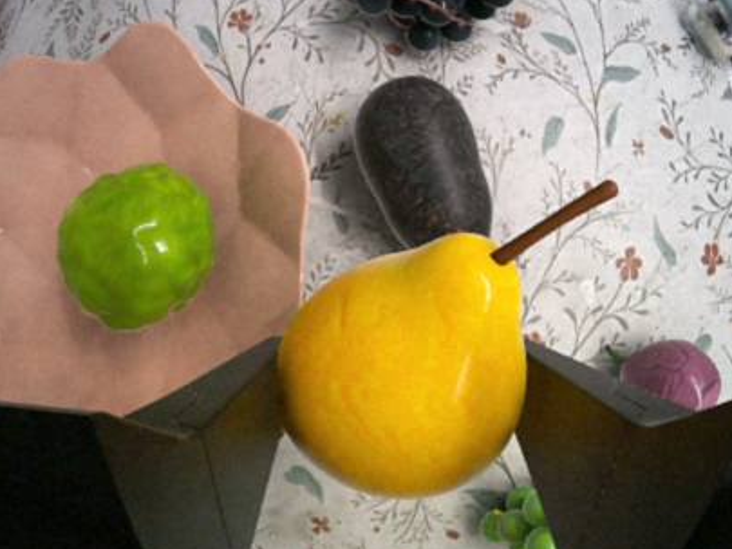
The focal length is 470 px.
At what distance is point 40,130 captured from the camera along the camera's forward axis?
0.212 meters

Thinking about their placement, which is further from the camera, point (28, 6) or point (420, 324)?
point (28, 6)

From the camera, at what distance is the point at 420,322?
7.6cm

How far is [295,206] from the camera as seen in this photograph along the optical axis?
0.179m

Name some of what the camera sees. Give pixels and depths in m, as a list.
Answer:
- dark avocado [432, 165]: 0.185 m
- green round fruit [161, 237]: 0.173 m
- yellow fruit [369, 372]: 0.077 m

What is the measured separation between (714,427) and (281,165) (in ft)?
0.547

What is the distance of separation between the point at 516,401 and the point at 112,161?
0.782ft

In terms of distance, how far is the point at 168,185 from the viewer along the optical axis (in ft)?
0.594

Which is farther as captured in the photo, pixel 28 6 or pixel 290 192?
pixel 28 6

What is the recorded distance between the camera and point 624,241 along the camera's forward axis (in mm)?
237

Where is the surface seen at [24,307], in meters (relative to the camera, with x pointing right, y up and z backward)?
(-0.206, -0.016, -0.231)

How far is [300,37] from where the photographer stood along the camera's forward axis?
0.809 ft

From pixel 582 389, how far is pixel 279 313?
144 millimetres

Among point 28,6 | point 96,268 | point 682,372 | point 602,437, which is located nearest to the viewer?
point 602,437

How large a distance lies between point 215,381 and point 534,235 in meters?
0.058

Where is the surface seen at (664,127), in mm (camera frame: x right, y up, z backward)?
(181, 92, -237)

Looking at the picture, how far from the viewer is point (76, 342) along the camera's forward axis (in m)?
0.240

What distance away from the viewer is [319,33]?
0.246m
